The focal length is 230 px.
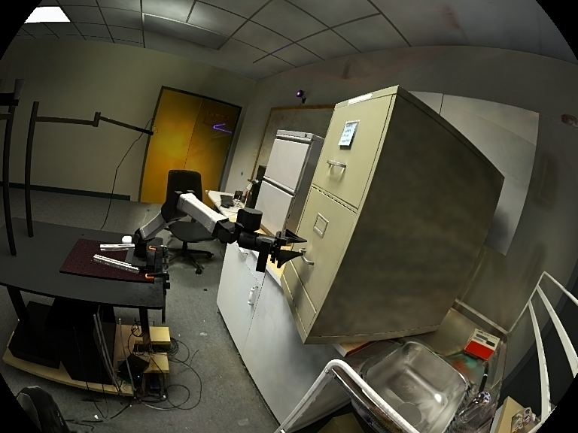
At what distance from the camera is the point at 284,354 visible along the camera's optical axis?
92.6cm

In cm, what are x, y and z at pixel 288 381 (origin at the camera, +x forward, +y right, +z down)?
(87.5, -0.2, 78.3)

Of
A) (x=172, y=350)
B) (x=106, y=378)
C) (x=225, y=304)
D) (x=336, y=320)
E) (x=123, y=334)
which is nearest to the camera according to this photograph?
(x=336, y=320)

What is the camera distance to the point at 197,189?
2291 mm

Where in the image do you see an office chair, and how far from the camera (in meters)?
(190, 228), 2.215 meters

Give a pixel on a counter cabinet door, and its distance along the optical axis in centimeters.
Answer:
(240, 307), 136.2 centimeters

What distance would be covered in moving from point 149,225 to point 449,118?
1.62m

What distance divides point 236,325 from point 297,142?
1263mm

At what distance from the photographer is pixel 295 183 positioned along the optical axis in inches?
49.65

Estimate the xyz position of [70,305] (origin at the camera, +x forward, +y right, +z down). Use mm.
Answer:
(645, -1025, 418)

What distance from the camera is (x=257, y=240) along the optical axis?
0.66 metres

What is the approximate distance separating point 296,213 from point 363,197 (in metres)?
0.82

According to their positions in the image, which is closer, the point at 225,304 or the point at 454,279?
the point at 454,279

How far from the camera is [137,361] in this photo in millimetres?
895

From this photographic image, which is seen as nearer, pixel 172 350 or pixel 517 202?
pixel 517 202

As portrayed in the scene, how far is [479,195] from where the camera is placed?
62.2cm

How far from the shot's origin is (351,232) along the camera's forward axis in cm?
53.8

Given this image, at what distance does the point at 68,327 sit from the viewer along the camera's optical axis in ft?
1.79

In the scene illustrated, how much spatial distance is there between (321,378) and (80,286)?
0.94 m
